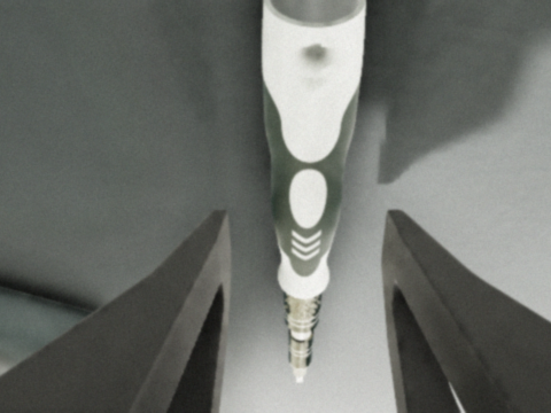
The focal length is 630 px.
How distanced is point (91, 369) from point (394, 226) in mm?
63

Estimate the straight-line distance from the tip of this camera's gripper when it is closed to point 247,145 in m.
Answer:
0.02

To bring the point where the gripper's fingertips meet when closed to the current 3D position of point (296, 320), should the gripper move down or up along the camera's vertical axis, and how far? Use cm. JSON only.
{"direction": "down", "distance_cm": 2.3}

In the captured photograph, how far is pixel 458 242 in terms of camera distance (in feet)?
0.49

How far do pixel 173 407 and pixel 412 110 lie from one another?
69mm

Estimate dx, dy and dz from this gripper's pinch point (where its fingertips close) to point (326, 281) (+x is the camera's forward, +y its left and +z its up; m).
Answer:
(0.022, -0.006, -0.012)

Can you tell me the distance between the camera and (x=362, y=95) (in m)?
0.12

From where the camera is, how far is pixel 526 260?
0.16 meters

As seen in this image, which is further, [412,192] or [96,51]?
[412,192]

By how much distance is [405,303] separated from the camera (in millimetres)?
114

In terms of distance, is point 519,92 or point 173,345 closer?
point 173,345

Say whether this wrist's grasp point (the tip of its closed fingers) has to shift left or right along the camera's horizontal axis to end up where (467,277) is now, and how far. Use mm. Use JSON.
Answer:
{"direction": "right", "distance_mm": 21}

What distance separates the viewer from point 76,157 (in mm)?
130

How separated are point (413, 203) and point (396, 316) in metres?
0.04

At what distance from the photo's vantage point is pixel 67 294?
17.1cm

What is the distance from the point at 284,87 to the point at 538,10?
4.5 cm

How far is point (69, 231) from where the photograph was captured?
14.9cm

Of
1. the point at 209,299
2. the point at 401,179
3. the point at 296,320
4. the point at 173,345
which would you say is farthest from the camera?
the point at 296,320

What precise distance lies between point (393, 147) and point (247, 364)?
0.10 metres

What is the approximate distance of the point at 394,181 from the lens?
134 mm

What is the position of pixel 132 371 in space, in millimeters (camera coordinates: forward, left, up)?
(66, 15, -17)

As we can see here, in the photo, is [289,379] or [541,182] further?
[289,379]

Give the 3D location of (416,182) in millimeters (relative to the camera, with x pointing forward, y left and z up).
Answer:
(134, -30, 5)

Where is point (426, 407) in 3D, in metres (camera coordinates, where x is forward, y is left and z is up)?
(0.105, -0.025, -0.034)

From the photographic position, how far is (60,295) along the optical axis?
171 millimetres

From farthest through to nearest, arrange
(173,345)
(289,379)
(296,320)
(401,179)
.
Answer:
1. (289,379)
2. (296,320)
3. (401,179)
4. (173,345)
